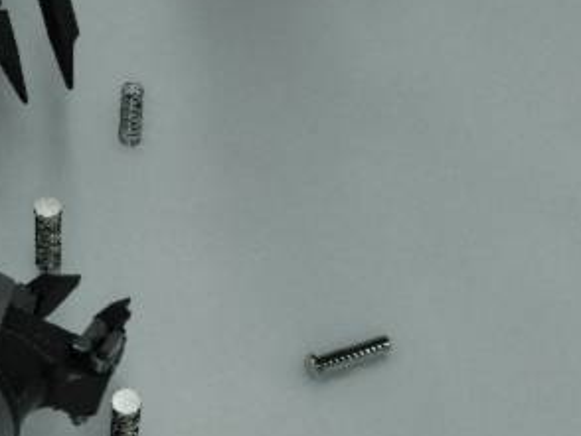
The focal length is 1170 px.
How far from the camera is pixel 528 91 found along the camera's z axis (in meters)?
0.964

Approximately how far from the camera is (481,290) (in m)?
0.823

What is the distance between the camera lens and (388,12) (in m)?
0.997

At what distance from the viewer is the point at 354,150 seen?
0.889 metres

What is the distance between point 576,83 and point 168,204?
0.375m

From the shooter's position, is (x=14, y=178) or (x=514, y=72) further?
(x=514, y=72)

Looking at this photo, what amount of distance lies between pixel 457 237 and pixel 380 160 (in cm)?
8.7

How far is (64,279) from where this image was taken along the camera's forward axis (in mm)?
674

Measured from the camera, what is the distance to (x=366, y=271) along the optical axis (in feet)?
2.682

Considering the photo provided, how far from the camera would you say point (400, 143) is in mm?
902

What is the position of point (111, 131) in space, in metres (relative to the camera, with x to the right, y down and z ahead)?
(-0.129, -0.063, 0.861)

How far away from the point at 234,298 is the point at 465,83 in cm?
29.9

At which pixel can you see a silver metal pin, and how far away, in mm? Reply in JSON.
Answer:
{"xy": [332, 358], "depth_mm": 751}

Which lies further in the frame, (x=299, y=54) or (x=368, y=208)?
(x=299, y=54)

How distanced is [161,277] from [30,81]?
19.7 cm

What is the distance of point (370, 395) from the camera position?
754 millimetres

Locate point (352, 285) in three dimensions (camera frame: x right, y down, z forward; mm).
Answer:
(43, 46, 808)

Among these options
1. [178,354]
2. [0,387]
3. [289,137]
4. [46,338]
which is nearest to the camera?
[0,387]
